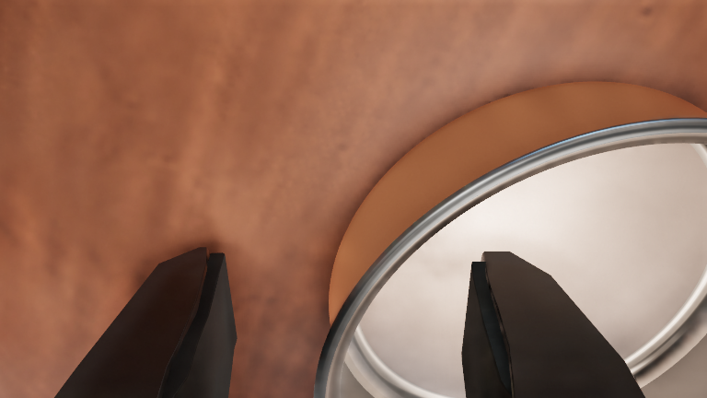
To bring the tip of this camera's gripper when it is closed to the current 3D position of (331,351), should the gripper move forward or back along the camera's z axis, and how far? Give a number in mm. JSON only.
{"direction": "back", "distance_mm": 22}

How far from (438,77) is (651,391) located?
9.4 cm

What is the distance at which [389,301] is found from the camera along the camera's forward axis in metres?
0.137

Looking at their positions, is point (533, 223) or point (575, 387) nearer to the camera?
point (575, 387)

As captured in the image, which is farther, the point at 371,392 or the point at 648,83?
the point at 371,392

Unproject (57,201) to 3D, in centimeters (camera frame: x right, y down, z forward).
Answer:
(-5.1, 0.0, 11.6)

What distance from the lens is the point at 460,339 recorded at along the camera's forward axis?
14.6 centimetres

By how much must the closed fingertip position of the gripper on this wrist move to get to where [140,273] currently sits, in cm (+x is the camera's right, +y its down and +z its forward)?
(-3.9, -0.3, 0.2)

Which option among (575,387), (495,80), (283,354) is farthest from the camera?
(283,354)

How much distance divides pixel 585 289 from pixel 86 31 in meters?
0.110

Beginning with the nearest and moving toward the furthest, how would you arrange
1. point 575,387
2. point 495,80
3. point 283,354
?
1. point 575,387
2. point 495,80
3. point 283,354

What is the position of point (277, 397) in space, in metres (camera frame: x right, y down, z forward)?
(-0.017, 0.045, 0.150)

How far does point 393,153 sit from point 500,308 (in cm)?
3.4

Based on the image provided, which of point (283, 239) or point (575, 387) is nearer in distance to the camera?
point (575, 387)

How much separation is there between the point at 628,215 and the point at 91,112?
0.103 meters

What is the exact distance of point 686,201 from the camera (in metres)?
0.134

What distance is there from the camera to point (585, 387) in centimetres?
8.7

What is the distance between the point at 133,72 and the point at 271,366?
0.231ft

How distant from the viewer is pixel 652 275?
0.144m

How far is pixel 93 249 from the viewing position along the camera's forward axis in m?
0.122

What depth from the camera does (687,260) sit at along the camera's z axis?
0.143 metres

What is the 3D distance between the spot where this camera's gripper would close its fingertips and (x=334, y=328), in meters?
0.025

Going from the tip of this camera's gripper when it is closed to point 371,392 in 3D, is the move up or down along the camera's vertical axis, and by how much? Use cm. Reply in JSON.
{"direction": "down", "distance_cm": 2.5}

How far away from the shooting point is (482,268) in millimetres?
114

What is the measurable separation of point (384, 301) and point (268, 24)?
0.203 ft

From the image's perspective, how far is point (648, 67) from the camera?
0.117 m

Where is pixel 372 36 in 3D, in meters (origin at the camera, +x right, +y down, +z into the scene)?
(0.003, -0.026, 0.107)
